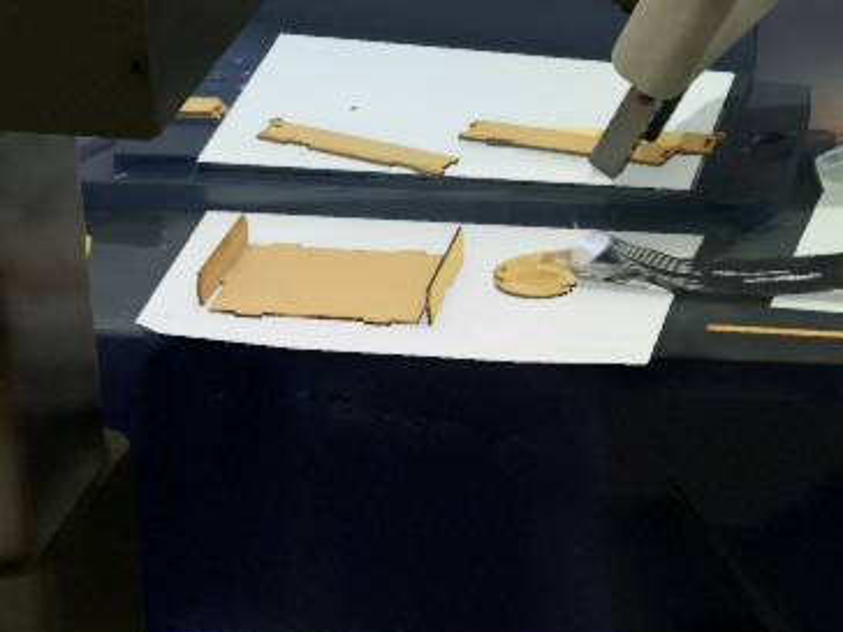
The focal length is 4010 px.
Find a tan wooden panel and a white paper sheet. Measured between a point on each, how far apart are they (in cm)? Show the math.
Tan wooden panel: pixel (311, 276), depth ≈ 227.5 cm
White paper sheet: pixel (612, 318), depth ≈ 222.4 cm
Offset across the image ≈ 17.2 cm
Depth offset = 227.5 - 222.4 = 5.1 cm
Total distance = √(offset across the image² + depth offset²) = √(17.2² + 5.1²) = 17.9 cm
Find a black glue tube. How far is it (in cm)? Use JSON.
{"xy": [695, 276], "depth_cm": 225.6}
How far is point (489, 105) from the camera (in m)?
2.415
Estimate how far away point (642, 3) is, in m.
2.185
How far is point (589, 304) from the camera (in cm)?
224.0
